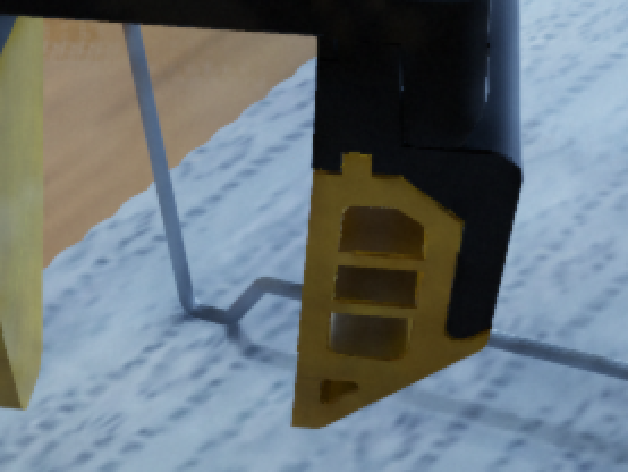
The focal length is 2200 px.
If you measured from the camera, how much farther would the spot at pixel (218, 148) be than the spot at pixel (359, 218)? Roughly is fine.
37 cm.
What's the depth to the spot at pixel (574, 162)? Roughly is fine.
62 cm.
Checking: how far is the spot at pixel (94, 107) from my camera right now? Roughly is fine.
69 cm.
